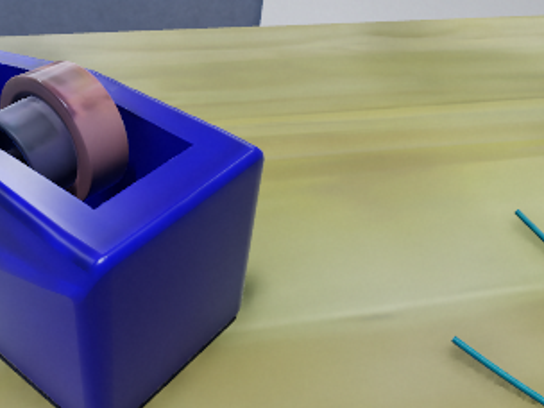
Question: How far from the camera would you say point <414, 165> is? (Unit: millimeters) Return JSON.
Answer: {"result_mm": 268}

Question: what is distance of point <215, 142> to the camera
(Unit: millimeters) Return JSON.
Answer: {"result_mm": 152}

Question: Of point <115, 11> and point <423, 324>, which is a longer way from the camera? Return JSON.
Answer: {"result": "point <115, 11>"}

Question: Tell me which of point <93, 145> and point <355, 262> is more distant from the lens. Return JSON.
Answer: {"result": "point <355, 262>"}

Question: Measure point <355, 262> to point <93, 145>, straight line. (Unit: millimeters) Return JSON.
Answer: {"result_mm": 106}

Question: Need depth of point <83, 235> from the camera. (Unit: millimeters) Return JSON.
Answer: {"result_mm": 123}

